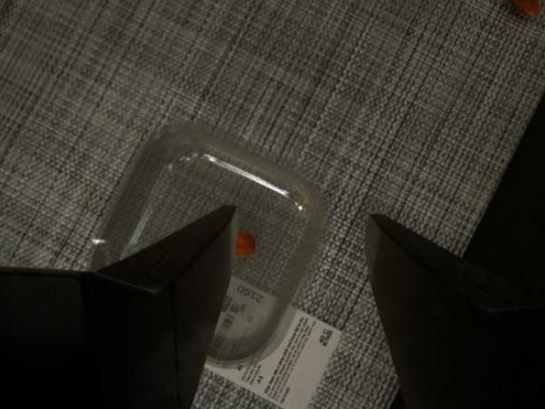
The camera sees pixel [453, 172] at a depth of 7 inches.
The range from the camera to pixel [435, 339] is 3 inches.
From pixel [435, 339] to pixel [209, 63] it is 7 inches.
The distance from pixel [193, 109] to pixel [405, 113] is 4 inches.
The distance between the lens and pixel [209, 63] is 8 inches.
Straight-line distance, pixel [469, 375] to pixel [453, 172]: 6 inches.
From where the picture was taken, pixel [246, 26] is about 8 inches away.
